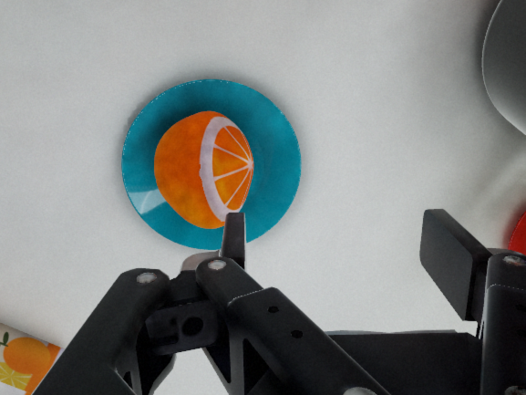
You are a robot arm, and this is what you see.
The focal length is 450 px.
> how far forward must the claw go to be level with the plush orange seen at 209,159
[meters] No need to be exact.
0.04 meters.
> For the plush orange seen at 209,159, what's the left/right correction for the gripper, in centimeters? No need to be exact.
Left by 5 centimeters.
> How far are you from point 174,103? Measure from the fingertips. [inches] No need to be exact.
4 inches.
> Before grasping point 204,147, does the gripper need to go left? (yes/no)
Yes.
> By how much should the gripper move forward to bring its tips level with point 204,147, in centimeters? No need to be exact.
4 centimeters.
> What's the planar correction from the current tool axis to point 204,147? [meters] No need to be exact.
Left by 0.05 meters, up by 0.02 meters.
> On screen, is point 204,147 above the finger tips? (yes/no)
Yes.
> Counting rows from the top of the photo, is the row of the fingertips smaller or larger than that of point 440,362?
Smaller.
